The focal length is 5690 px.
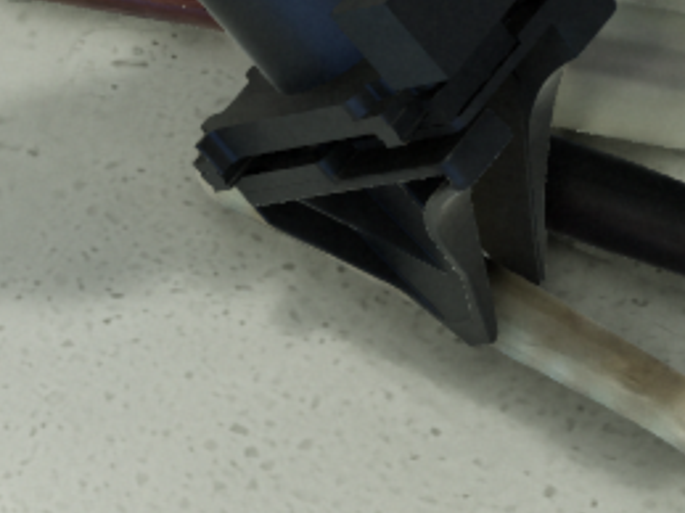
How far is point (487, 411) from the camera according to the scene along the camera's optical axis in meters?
1.52

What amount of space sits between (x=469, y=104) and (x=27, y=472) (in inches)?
6.79

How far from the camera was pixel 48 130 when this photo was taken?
5.179 feet

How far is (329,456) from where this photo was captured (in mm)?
1511

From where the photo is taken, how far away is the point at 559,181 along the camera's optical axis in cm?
155.1

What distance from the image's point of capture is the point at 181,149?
157.7 centimetres

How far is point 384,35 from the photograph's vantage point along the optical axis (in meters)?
1.36

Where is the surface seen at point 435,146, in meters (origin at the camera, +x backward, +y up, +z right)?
(-1.421, 0.027, 0.023)

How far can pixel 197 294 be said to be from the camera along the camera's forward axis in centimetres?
154.4

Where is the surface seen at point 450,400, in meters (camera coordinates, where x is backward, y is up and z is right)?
(-1.526, -0.039, 0.029)

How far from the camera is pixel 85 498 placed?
1497 mm

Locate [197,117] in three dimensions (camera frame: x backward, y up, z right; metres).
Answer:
(-1.585, 0.039, -0.040)

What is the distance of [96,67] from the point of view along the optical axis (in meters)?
1.59
